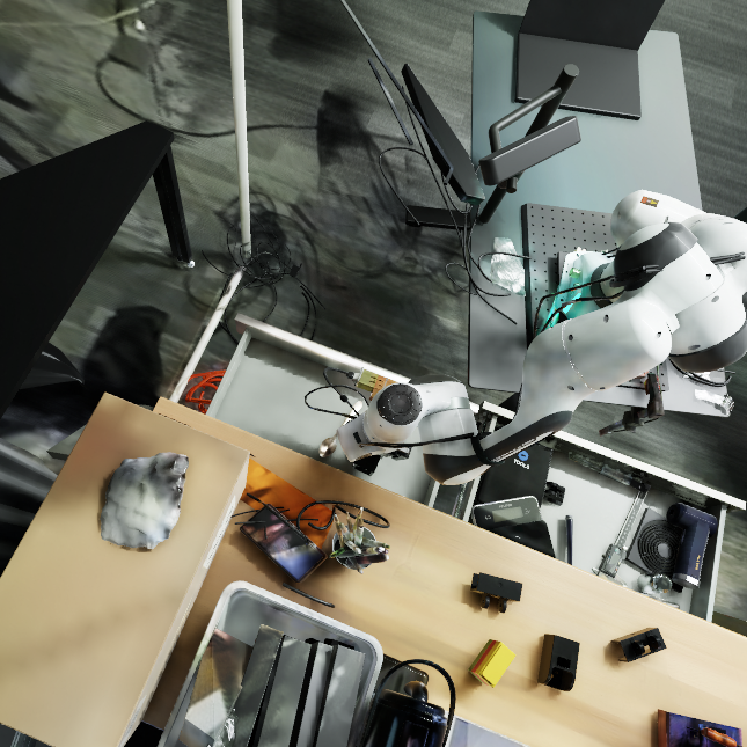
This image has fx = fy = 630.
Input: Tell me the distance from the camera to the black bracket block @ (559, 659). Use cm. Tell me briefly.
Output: That's 109.4 cm.
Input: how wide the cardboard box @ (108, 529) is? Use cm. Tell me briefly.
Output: Probably around 27.0 cm.
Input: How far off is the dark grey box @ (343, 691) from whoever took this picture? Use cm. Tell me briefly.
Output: Depth: 91.1 cm.
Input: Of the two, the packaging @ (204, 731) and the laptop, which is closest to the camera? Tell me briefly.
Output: Going with the packaging.
